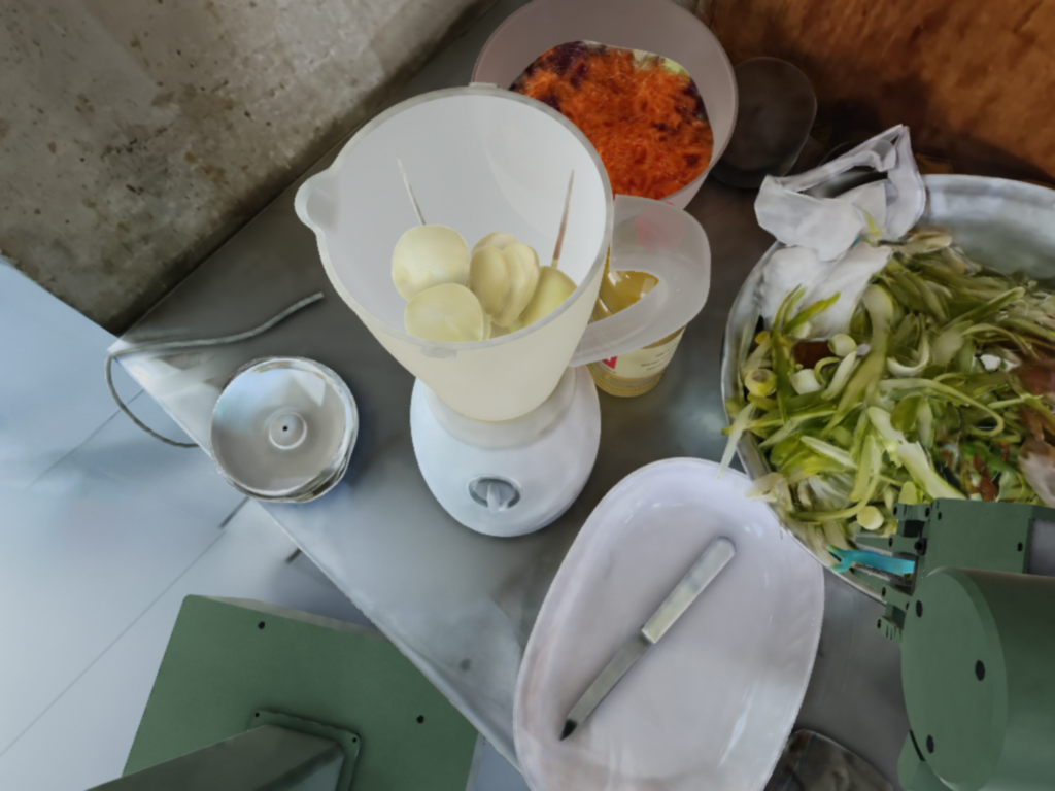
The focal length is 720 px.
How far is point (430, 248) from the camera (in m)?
0.437
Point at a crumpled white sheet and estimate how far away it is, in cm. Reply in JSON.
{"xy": [815, 258], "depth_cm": 64.7}
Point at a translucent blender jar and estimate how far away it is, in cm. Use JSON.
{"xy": [472, 155], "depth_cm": 41.9}
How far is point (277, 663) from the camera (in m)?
1.186
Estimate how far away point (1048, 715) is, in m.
0.160
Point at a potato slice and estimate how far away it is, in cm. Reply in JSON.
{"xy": [517, 261], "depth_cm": 44.5}
